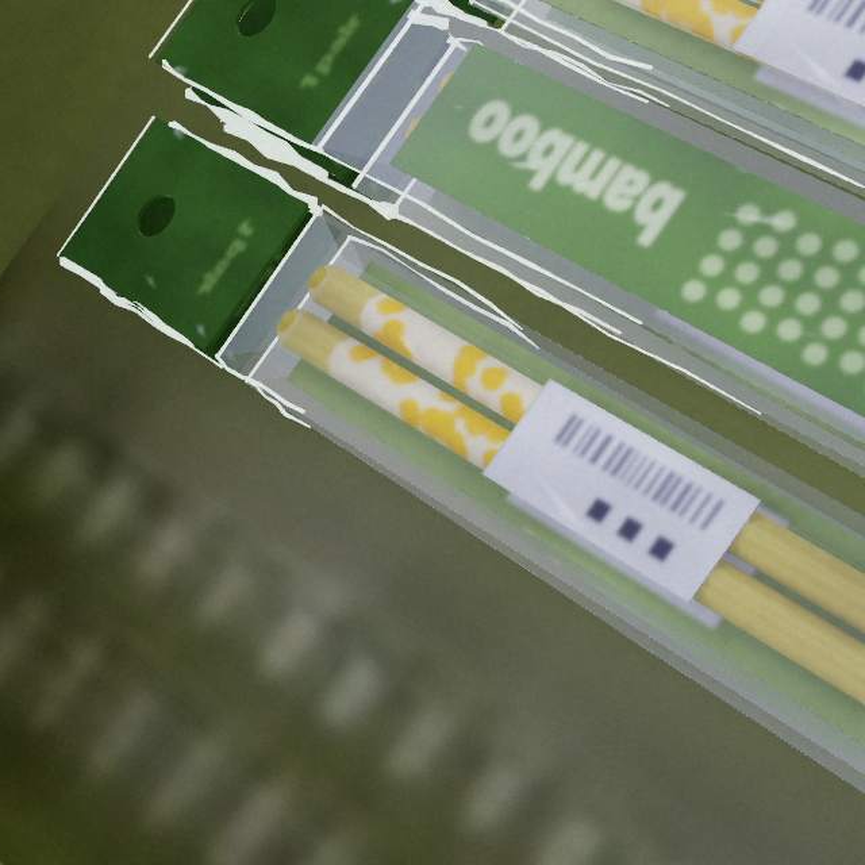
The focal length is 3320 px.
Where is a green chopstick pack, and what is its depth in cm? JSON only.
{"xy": [573, 161], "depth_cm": 40.1}
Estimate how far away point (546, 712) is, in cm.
39.3
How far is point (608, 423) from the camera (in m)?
0.388
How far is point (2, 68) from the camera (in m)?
0.477
